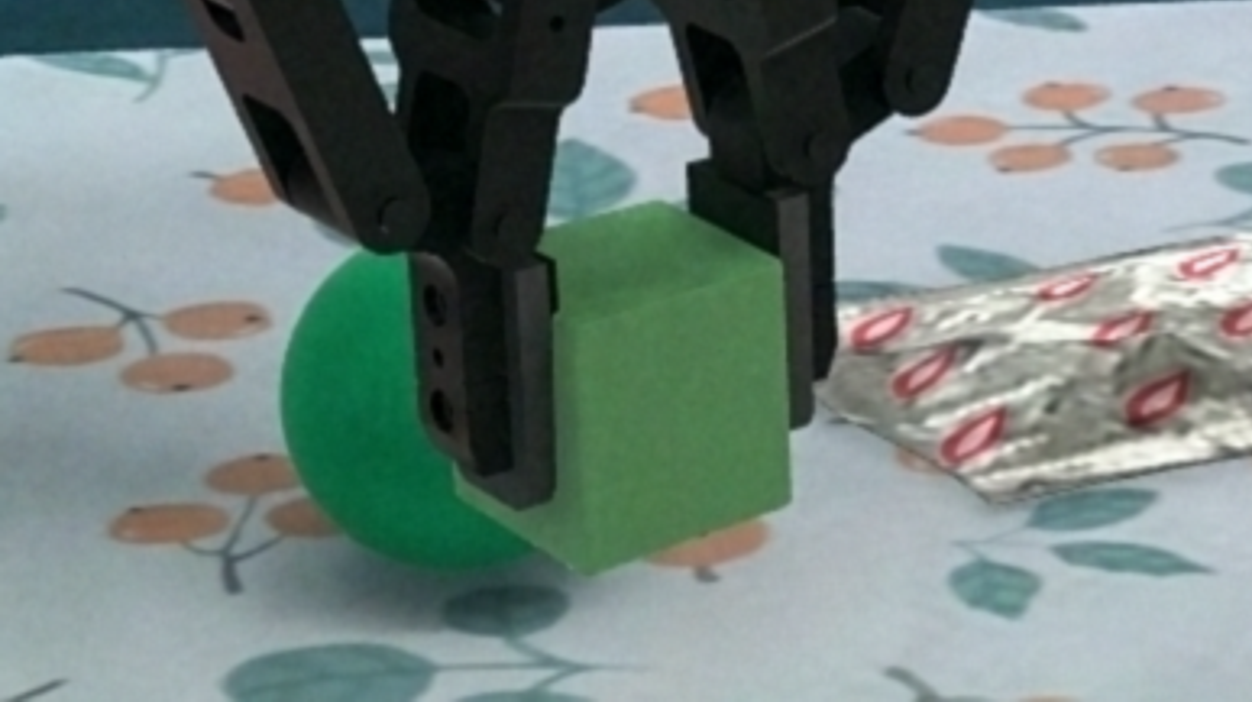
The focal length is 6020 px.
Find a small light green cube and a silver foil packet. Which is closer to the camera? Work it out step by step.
Small light green cube: at (638, 448), depth ~ 84.8 cm
Silver foil packet: at (1250, 325), depth ~ 115.6 cm
Comparison: 84.8 < 115.6
Closer to the camera: small light green cube
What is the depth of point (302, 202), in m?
0.829
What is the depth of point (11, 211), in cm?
126.1
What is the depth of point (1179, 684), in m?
1.022
